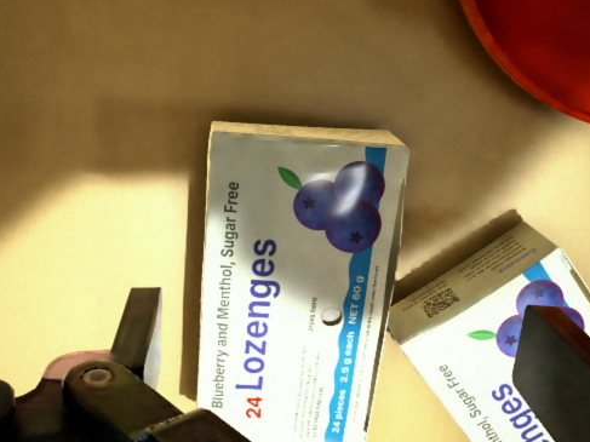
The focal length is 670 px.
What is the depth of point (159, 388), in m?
0.276
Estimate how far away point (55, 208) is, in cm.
25.0
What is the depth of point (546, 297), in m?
0.232
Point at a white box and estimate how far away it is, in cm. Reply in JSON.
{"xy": [321, 212], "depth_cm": 21.9}
